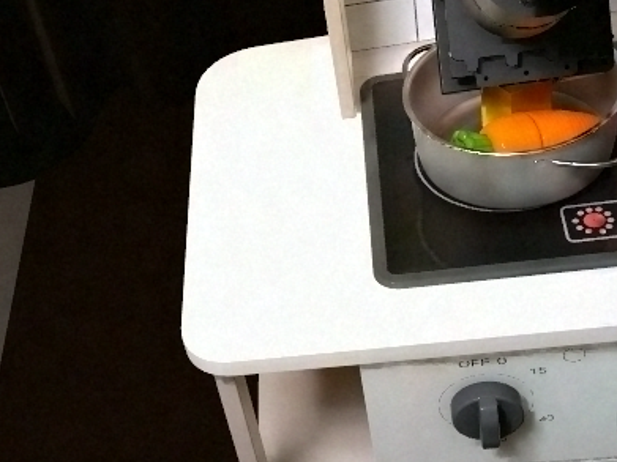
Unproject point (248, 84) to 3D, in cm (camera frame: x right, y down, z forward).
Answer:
(-4.2, -10.1, 86.7)

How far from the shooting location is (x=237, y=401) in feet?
2.425

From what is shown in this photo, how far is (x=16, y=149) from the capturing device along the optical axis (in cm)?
174.8

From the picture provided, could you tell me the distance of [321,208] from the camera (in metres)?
0.766

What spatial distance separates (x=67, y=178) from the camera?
1693mm

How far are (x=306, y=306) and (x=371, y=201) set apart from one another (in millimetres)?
87

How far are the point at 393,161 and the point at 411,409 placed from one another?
0.153 m

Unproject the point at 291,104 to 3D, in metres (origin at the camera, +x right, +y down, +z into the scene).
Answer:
(-0.012, -0.084, 0.843)

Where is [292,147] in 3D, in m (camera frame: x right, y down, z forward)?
(-0.011, -0.053, 0.811)

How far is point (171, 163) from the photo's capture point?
1685mm

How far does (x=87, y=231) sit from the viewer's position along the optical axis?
1610 mm

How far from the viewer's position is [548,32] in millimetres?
669

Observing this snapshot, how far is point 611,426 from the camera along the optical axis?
744mm

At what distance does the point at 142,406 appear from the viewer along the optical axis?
54.49 inches
